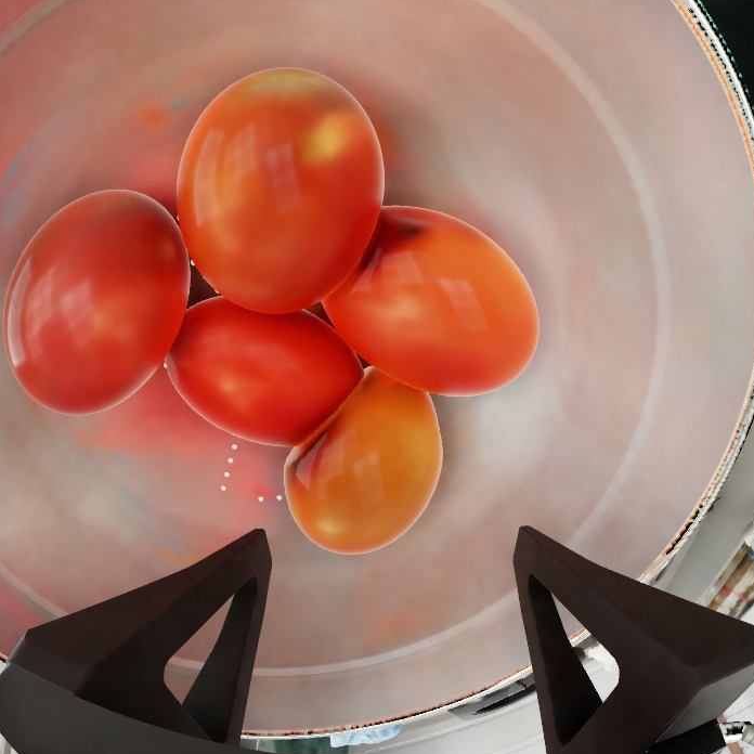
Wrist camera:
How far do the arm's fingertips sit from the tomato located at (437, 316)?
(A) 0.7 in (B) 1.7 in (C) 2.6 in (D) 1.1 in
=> C
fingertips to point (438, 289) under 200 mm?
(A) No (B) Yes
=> B
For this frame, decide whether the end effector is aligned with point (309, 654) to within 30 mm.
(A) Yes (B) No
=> B
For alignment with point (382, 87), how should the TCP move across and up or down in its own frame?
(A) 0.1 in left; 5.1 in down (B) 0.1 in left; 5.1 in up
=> B
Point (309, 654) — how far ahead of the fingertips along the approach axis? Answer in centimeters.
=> 0.9 cm.
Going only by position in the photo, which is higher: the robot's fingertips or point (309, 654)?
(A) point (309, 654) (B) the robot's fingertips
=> B
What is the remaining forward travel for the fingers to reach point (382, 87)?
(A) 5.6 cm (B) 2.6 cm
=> B
